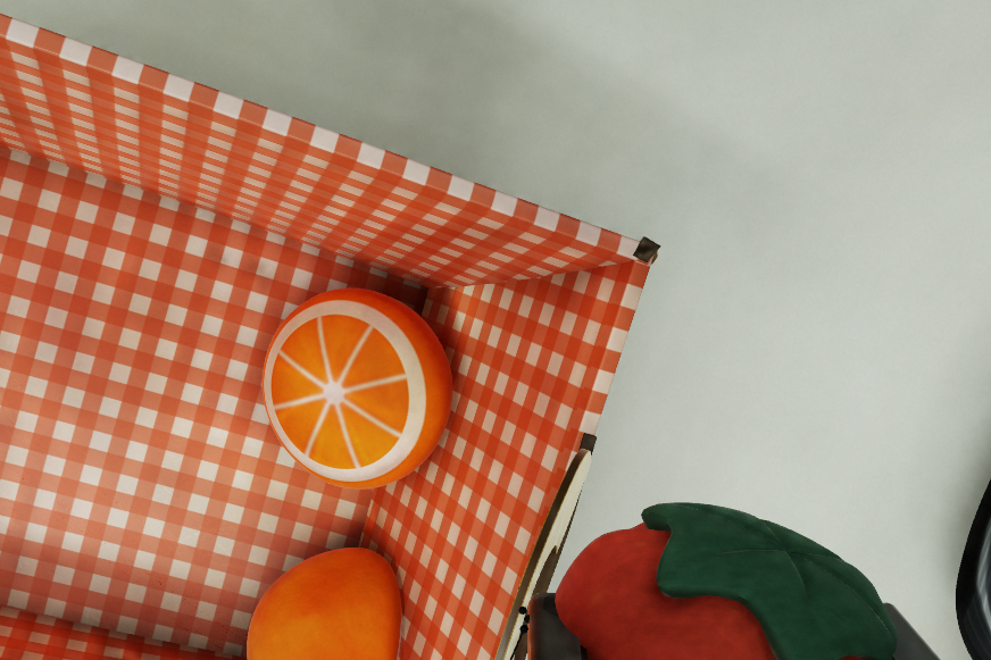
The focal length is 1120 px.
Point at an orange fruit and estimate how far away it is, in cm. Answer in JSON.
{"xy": [311, 640], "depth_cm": 30.2}
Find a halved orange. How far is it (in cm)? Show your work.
Pixel: (369, 376)
Edge pixels: (286, 317), (427, 457)
Span in the image = sqrt((427 - 286)**2 + (457 - 317)**2) = 199 px
Real span ~ 5.6 cm
Distance from the camera = focal length * real span / span in the image = 1120 * 5.6 / 199 = 31.5 cm
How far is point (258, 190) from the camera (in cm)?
28.3
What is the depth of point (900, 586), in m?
0.34
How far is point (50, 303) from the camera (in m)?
0.32
